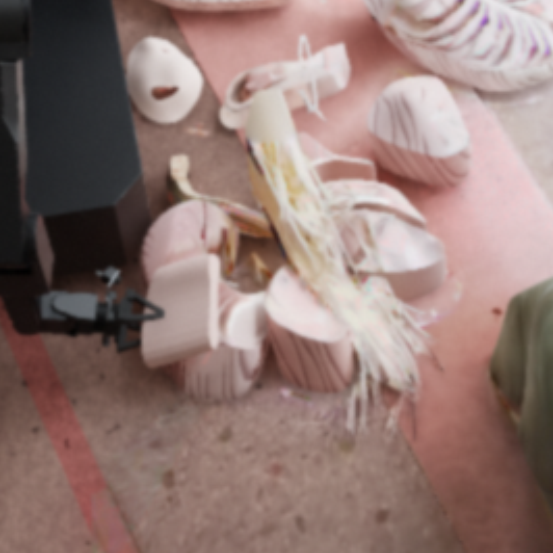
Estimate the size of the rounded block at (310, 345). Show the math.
True size: about 21.3 cm
Edge pixels: (300, 281), (319, 392)
Apparent size = sqrt((319 - 300)^2 + (392 - 281)^2) = 113 px
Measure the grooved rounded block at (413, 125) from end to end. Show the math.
True size: about 23.0 cm
Edge pixels: (396, 81), (438, 186)
Apparent size = sqrt((438 - 396)^2 + (186 - 81)^2) = 113 px
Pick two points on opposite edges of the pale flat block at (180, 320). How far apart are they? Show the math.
True size: about 18.6 cm
Edge pixels: (179, 359), (182, 260)
Apparent size = sqrt((182 - 179)^2 + (359 - 260)^2) = 99 px
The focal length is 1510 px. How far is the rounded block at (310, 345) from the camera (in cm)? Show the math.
Distance from the camera = focal length * true size / apparent size = 1510 * 21.3 / 113 = 284.6 cm
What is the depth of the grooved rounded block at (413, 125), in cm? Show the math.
Distance from the camera = focal length * true size / apparent size = 1510 * 23.0 / 113 = 307.3 cm
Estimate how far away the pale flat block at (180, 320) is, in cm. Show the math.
Distance from the camera = focal length * true size / apparent size = 1510 * 18.6 / 99 = 283.7 cm
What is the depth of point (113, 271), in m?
2.79
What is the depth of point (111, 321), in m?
2.70
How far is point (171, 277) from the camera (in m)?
2.78
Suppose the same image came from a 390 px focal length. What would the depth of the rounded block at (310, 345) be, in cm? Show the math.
Distance from the camera = focal length * true size / apparent size = 390 * 21.3 / 113 = 73.5 cm
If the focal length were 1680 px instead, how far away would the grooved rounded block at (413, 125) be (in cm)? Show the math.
Distance from the camera = focal length * true size / apparent size = 1680 * 23.0 / 113 = 341.9 cm
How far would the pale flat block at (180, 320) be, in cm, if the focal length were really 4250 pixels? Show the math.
Distance from the camera = focal length * true size / apparent size = 4250 * 18.6 / 99 = 798.5 cm
